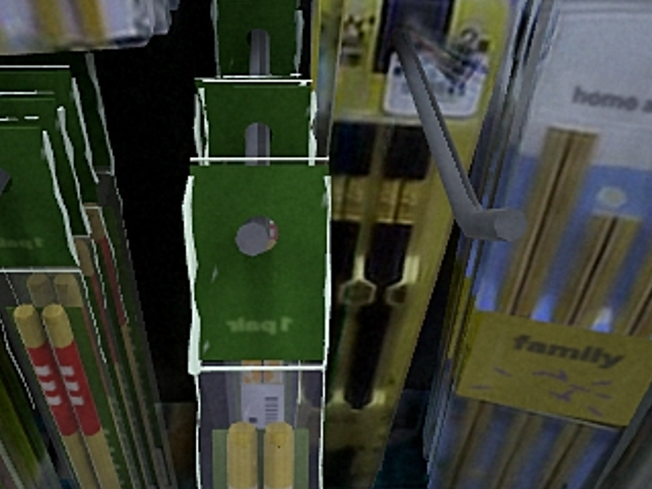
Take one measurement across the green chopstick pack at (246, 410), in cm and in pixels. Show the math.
Physical span ~ 2.4 cm
Endpoints: (198, 410), (322, 410)
Span in the image = 322 - 198 = 124 px
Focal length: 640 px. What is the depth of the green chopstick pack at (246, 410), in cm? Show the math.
Distance from the camera = focal length * physical span / span in the image = 640 * 2.4 / 124 = 12.4 cm
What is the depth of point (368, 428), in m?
0.320
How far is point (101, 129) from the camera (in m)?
0.177
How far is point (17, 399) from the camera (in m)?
0.228
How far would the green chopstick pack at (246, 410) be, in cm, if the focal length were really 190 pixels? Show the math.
Distance from the camera = focal length * physical span / span in the image = 190 * 2.4 / 124 = 3.7 cm
